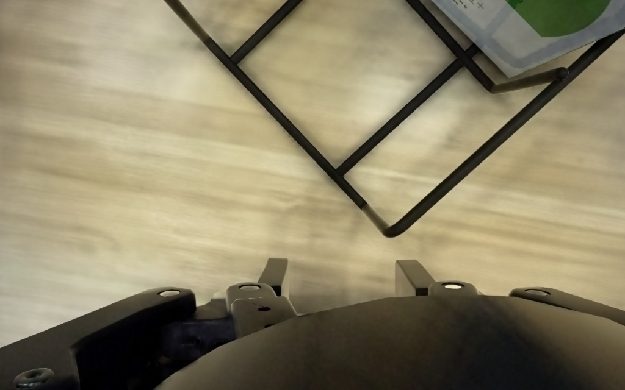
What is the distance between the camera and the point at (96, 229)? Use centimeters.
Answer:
19.2
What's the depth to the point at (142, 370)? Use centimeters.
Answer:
10.8
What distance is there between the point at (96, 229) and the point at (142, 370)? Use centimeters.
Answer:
10.1
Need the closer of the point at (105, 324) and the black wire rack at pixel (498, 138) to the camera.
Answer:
point at (105, 324)
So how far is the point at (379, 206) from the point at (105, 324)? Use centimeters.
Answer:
11.9
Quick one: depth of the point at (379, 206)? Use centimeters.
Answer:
19.1
